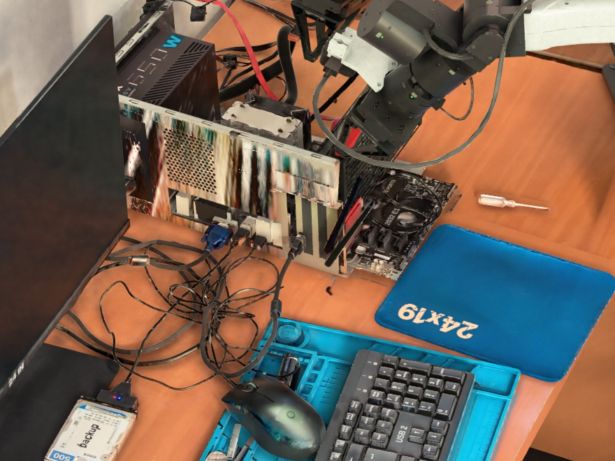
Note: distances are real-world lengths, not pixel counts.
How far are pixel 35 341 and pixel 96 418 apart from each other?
10.9 cm

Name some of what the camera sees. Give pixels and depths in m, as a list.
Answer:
- black mouse (284, 434): 2.180 m
- hard drive (82, 436): 2.225 m
- clear handled screwdriver (502, 203): 2.504 m
- black keyboard (419, 419): 2.221 m

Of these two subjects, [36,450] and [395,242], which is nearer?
[36,450]

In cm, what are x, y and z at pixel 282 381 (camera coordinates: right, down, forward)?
(-2.8, 17.1, 226.9)

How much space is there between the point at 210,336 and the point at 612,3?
1.964ft

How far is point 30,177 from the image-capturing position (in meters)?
2.103

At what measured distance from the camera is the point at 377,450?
2.179 m

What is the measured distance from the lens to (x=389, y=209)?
8.183ft

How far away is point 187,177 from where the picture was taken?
244.4 centimetres

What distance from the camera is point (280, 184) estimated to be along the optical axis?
2370mm

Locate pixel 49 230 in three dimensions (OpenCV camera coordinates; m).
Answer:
(-0.280, 0.000, 2.187)

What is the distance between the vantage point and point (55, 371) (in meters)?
2.314

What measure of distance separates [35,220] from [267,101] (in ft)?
1.417

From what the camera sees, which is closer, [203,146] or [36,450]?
[36,450]

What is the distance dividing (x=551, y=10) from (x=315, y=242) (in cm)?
48.9

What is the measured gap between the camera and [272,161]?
2357 mm

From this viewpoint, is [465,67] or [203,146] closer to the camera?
[465,67]

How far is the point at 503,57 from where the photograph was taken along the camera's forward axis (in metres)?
2.069
